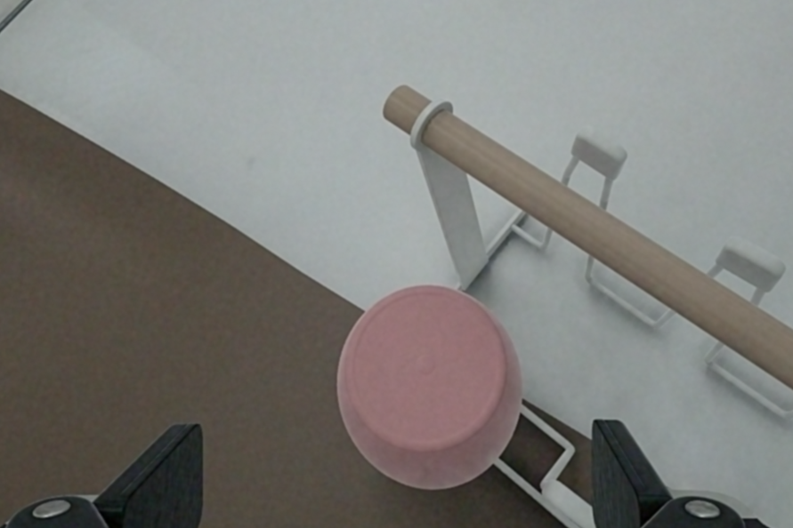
The camera is separated from the pink cup at (423,420) by 22.7 cm.
The gripper's remaining advance to be level with the surface at (707,164) is 26.6 cm.
Lining the jaws up with the white cup rack at (788,353) requires a translation of 10.6 cm right and 1.1 cm up.
Measured from the fingertips in the gripper frame, the surface at (635,226) lies 12.0 cm right, 2.6 cm up and 25.3 cm forward.
In the left-right direction, the surface at (707,164) is displaced from the claw by 16.7 cm right.
The gripper's remaining advance to be level with the white cup rack at (788,353) is 3.7 cm.
